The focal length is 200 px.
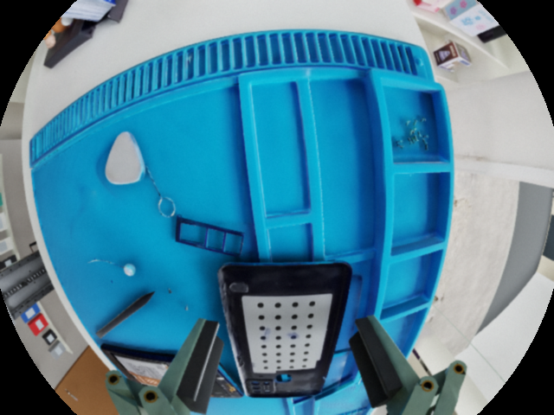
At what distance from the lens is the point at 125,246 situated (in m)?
0.10

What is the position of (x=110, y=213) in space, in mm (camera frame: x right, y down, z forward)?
(-108, 4, 97)

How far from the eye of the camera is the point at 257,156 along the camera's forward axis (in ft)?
0.30

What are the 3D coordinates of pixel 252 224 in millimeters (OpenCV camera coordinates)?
(-13, 9, 101)

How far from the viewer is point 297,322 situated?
10.9 centimetres

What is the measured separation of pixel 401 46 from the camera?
78 millimetres

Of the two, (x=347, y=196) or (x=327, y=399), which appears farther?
(x=327, y=399)

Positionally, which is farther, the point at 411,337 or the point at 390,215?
the point at 411,337

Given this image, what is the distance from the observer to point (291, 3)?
2.95 inches

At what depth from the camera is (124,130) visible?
8.7cm

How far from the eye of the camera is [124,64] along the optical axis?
7.9cm

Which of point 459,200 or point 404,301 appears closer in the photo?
point 404,301

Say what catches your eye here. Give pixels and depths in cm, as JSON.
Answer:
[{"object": "black phone back cover", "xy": [295, 297], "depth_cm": 10.4}, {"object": "sim tray", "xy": [239, 233], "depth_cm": 9.8}, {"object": "grey triangular pick", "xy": [123, 151], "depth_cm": 8.6}, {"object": "brown toy box", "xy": [447, 60], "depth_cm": 47.9}]

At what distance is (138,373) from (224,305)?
176 mm

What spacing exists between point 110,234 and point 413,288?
21.8cm

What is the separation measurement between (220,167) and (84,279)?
16.6 centimetres

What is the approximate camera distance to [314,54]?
0.272 feet

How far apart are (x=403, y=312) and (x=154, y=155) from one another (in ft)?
0.62
